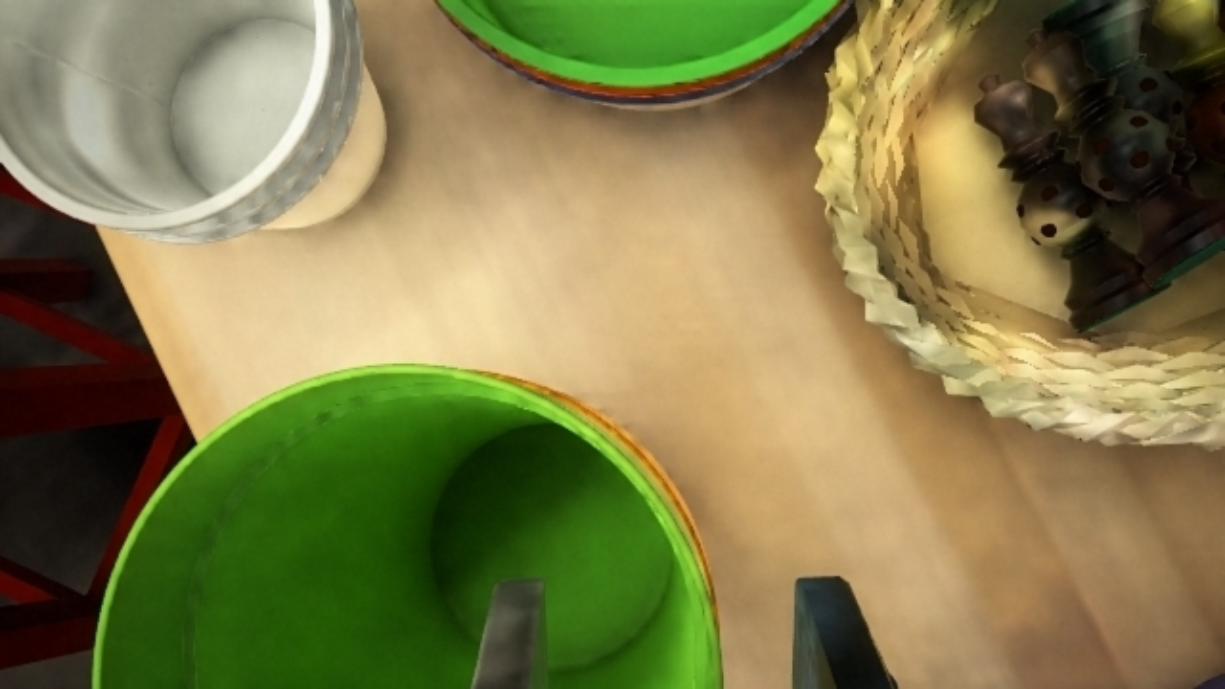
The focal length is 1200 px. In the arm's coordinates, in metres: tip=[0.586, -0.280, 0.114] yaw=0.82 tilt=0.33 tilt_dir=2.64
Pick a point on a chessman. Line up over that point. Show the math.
Chessman: pixel (1061, 203)
Where the gripper would land: (683, 575)
Offset right in the picture ≈ 0.095 m
Offset up in the picture ≈ 0.082 m
Picture right, in the arm's axes = (cos(yaw), sin(yaw)) = (cos(0.82), sin(0.82)) = (0.682, 0.731)
Picture up, in the arm's axes = (-sin(yaw), cos(yaw)) = (-0.731, 0.682)
Move = offset right × picture right + offset up × picture up = 0.095 × (0.682, 0.731) + 0.082 × (-0.731, 0.682) = (0.005, 0.125) m
Goal = tip + move = (0.586, -0.280) + (0.005, 0.125) = (0.591, -0.155) m
Length of the move = √(0.005² + 0.125²) = 0.125 m
Lined up to begin with (within 0.02 m)? 0.125 ≥ 0.02, so no
